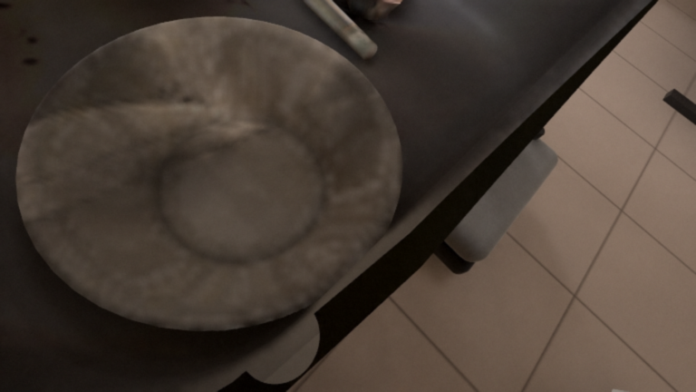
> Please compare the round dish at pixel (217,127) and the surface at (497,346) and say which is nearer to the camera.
the round dish at pixel (217,127)
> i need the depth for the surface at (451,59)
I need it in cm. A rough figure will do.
23 cm
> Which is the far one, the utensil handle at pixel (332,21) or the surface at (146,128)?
the utensil handle at pixel (332,21)
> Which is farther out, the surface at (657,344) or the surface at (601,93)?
the surface at (601,93)
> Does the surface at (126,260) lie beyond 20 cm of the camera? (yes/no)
no
